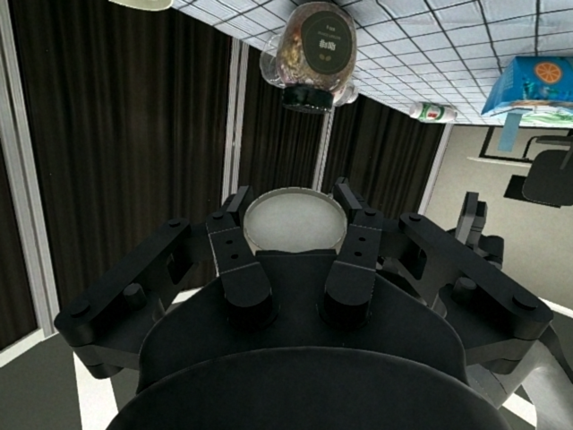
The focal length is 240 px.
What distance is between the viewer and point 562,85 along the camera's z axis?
28.7cm

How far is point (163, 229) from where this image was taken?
10.5 centimetres

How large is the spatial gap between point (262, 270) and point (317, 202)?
0.250 ft

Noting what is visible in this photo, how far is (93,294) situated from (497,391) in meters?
0.374

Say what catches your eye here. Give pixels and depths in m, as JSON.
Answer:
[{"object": "jar", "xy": [313, 33], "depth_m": 0.245}, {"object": "blue cookie package", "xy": [526, 90], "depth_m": 0.298}, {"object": "food package", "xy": [547, 116], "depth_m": 0.348}, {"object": "white bottle", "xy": [426, 109], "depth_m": 0.605}]

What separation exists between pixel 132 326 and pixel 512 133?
50.4cm

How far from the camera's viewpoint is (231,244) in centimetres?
8.6

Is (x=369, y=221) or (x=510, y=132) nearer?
(x=369, y=221)

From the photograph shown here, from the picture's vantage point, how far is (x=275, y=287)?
75mm

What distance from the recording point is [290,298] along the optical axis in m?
0.071

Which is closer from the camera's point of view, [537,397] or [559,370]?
[559,370]

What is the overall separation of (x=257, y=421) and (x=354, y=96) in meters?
0.537

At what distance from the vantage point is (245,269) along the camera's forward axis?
7.1 centimetres

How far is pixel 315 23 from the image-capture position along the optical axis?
0.244 metres

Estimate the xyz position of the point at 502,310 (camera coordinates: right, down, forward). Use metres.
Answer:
(0.059, 0.026, 0.066)

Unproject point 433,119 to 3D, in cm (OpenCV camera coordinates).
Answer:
(38.3, -24.8, 62.5)

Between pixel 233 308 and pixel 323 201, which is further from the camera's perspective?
pixel 323 201

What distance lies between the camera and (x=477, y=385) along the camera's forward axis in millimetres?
255
